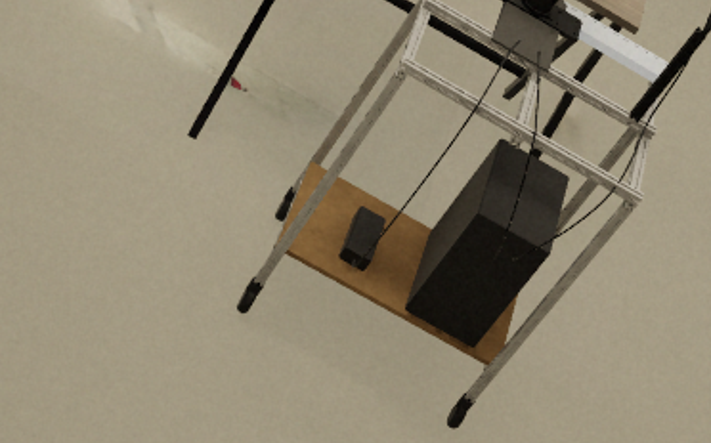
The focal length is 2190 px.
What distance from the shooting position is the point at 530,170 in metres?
4.235

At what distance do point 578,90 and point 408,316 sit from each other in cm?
56.3

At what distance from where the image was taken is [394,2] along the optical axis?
5048 mm

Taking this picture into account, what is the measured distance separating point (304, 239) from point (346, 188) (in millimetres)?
209

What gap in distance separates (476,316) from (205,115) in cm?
76.3

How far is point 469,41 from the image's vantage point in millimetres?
5067

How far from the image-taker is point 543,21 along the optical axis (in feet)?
13.604

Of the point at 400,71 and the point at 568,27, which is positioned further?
the point at 568,27

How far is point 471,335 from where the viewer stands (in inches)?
167.73

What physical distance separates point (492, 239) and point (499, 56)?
1068 mm

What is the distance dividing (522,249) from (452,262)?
145 millimetres

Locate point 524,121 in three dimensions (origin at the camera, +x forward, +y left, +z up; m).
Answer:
(3.965, -0.307, 0.182)

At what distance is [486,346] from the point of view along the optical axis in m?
4.307

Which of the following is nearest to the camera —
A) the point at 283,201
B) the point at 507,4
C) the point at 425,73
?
the point at 425,73

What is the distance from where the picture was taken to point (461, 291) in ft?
13.772

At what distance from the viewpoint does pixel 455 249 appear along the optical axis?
4.138 metres

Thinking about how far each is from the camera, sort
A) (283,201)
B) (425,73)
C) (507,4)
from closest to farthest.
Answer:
(425,73)
(507,4)
(283,201)

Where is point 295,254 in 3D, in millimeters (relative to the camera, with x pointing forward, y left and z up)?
(4226, 116, -65)

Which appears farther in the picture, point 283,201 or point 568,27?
point 283,201

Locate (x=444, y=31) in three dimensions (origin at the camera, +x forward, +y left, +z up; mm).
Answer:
(5065, -206, 441)

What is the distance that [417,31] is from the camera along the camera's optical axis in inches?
157.23

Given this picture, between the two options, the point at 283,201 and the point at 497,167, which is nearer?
the point at 497,167

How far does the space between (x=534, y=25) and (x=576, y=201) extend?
40.9 centimetres
